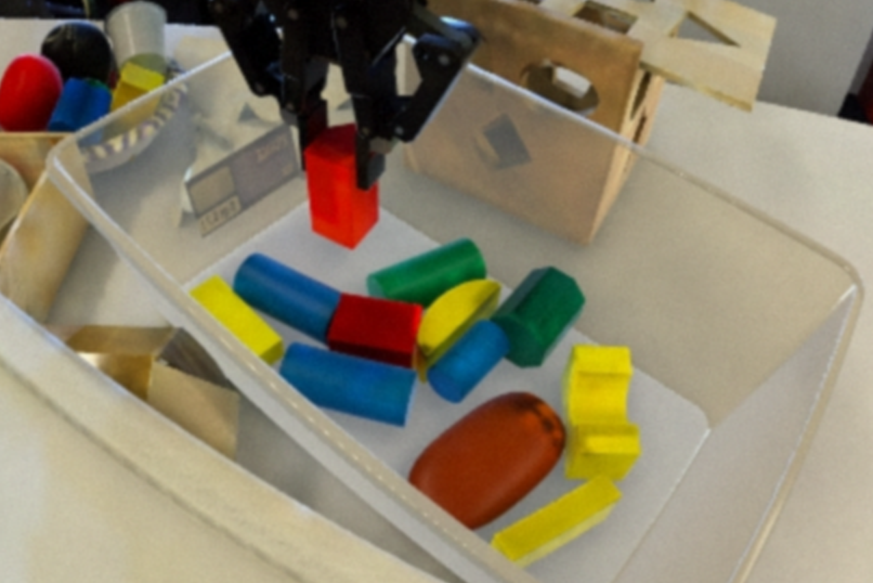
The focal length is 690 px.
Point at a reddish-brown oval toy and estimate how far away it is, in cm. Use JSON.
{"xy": [468, 464], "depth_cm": 28.7}
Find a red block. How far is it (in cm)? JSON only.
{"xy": [336, 183], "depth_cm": 35.8}
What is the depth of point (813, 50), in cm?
152.4
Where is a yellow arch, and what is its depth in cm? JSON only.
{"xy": [590, 423], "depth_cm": 29.1}
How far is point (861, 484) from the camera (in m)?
0.284
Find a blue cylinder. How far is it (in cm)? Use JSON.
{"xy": [349, 393], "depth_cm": 31.0}
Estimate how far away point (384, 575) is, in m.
0.219
